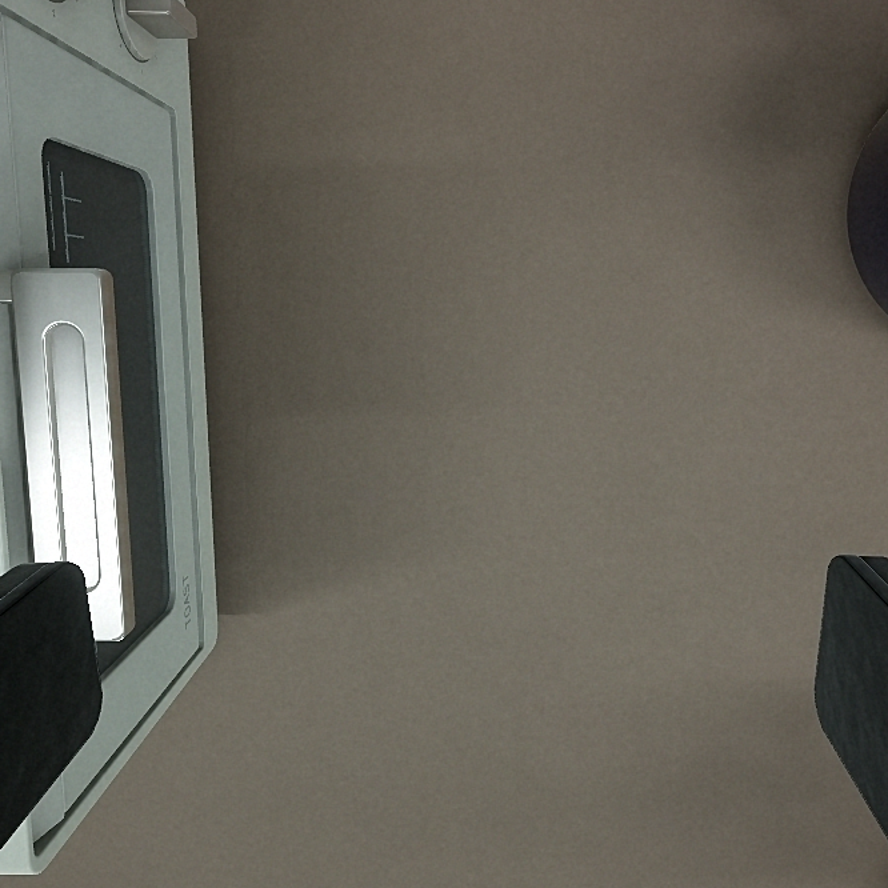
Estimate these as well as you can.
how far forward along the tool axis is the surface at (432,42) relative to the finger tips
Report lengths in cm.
It's 34.6 cm.
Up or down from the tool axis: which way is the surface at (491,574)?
Move the gripper down.
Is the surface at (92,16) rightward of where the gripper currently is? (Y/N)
N.
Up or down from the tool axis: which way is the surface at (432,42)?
Move the gripper up.
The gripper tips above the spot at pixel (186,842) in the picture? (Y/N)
Y.
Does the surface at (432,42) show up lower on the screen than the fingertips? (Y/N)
N.
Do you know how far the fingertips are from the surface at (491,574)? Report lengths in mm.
352 mm away.
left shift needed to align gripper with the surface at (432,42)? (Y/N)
Y.
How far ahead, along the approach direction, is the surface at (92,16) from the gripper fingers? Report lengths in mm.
224 mm along the approach axis.
